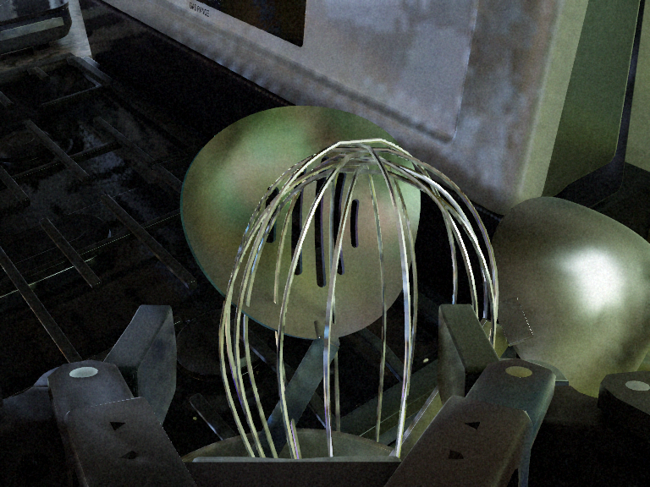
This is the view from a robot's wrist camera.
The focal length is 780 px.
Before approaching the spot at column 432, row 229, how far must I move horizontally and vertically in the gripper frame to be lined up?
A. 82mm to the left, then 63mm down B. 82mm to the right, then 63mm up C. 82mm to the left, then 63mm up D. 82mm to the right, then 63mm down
D.
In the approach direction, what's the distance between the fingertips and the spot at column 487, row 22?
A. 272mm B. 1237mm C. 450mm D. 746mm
A.
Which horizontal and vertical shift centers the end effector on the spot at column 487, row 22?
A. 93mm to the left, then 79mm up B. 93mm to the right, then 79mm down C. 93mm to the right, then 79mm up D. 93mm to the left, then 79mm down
C.
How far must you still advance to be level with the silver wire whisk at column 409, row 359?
8mm.
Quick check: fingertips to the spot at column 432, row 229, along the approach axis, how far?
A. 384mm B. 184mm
A.
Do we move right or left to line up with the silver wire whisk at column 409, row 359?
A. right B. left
A.
